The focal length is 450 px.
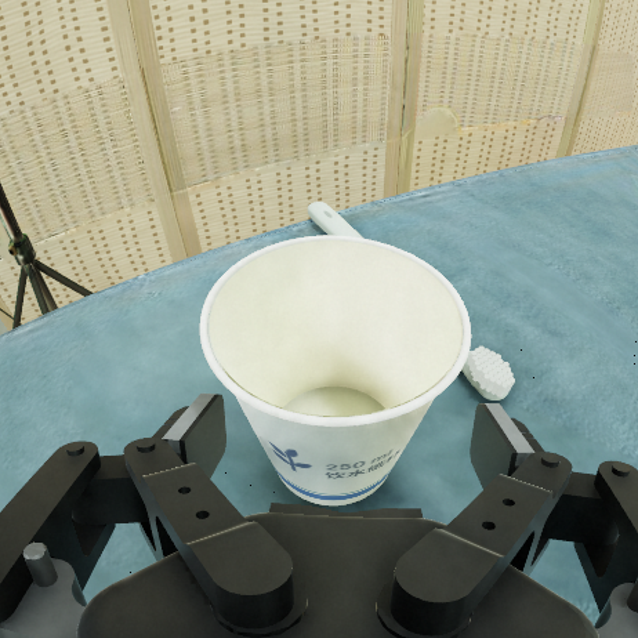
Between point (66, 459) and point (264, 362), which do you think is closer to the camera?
point (66, 459)

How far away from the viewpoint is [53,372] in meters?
0.22

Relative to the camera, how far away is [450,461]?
179 millimetres

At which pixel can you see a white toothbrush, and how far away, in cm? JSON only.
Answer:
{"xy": [492, 385], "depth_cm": 19.4}

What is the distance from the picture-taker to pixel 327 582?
63 millimetres

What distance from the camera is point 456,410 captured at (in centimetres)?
19.7

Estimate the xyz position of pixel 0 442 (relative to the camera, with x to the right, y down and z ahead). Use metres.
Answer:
(-0.166, 0.061, 0.186)

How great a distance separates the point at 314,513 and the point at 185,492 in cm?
2.6

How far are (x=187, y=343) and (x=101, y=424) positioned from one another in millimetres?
62

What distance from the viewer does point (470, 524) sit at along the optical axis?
68mm

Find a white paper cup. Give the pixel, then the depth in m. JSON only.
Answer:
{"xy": [356, 327], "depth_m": 0.172}

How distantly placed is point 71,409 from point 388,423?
171mm

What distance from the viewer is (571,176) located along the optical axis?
1.201 feet

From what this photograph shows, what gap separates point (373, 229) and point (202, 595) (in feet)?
0.87

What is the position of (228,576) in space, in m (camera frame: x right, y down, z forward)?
(-0.013, 0.035, 0.054)

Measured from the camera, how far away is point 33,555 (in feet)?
0.20

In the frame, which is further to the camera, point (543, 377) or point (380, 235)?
point (380, 235)

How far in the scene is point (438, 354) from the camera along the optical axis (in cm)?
13.9
